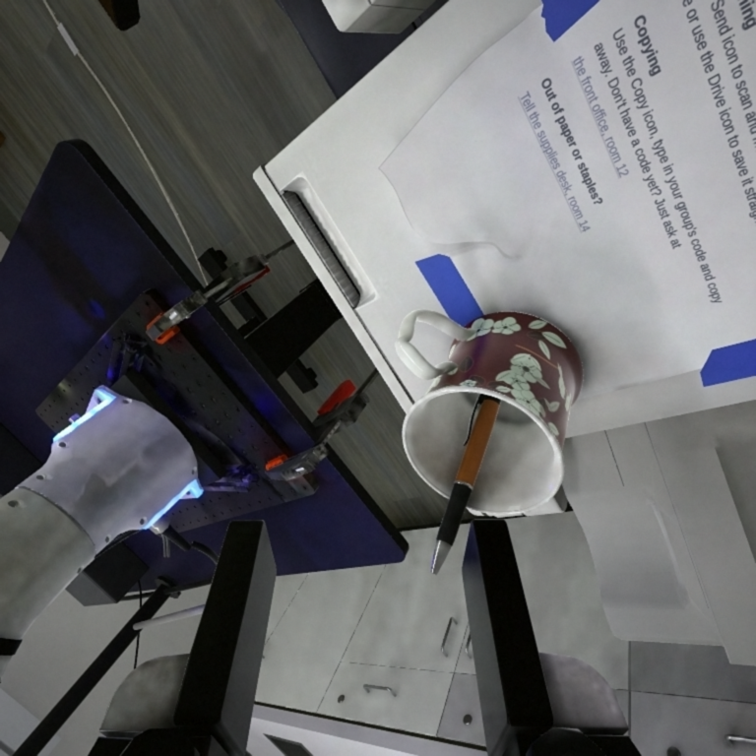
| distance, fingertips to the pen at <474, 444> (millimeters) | 206 |
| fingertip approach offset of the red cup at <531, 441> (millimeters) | 164 |
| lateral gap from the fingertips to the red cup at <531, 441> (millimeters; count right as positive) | 106 |
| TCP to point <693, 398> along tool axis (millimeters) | 163 |
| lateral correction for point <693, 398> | right |
